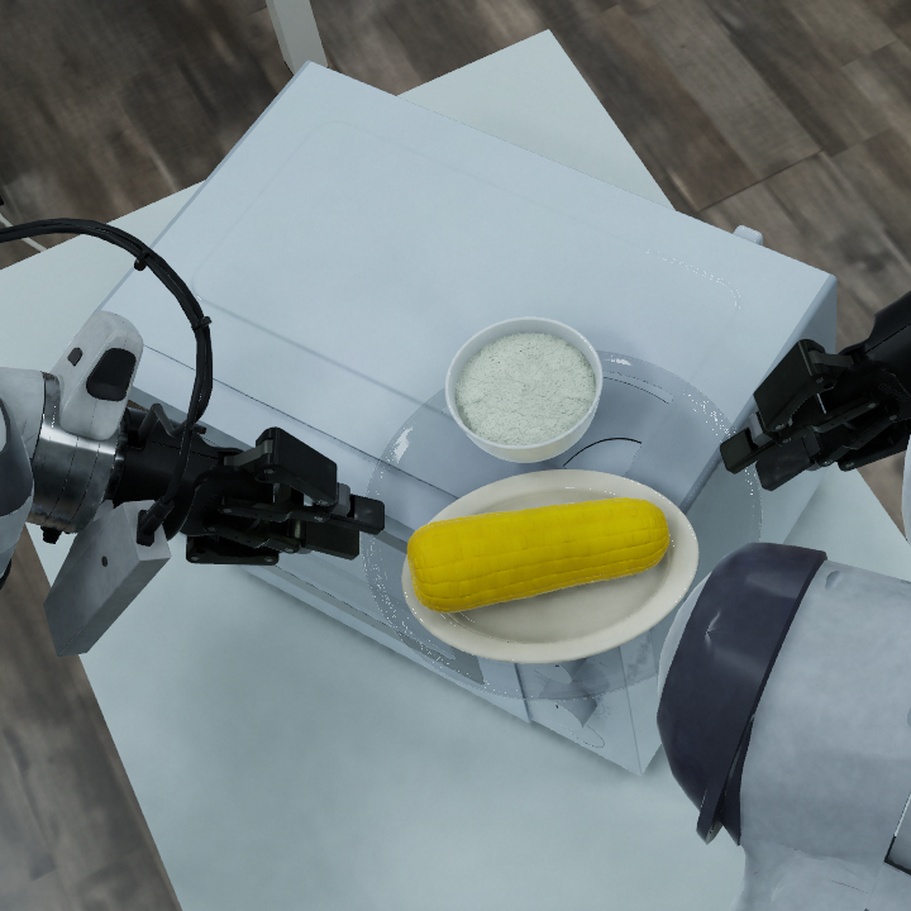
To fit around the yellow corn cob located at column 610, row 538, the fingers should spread five centimetres.
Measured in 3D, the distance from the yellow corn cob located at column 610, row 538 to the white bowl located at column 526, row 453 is eight centimetres.
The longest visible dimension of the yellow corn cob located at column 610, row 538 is sixteen centimetres.
